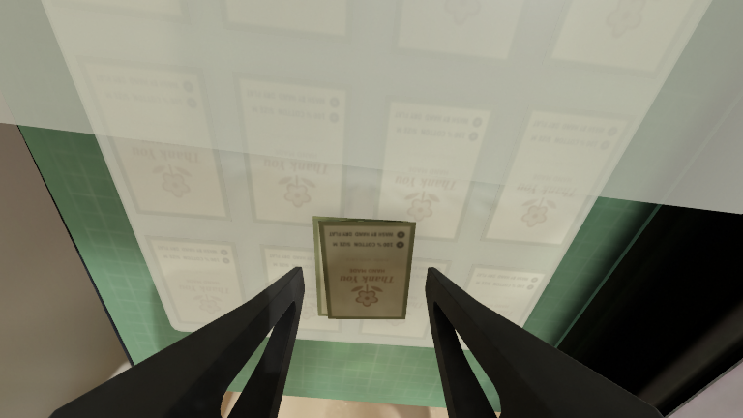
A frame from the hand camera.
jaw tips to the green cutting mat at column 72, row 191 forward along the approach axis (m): 0.019
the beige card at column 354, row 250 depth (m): 0.120
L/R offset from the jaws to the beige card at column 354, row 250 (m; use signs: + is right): -0.005
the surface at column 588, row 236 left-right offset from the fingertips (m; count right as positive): 0.114
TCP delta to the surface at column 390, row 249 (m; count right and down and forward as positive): 0.012, -0.009, 0.009
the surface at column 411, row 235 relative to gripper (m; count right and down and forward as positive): 0.022, -0.017, 0.009
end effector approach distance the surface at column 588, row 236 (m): 0.018
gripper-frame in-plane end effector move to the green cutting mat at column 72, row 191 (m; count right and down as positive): -0.135, -0.036
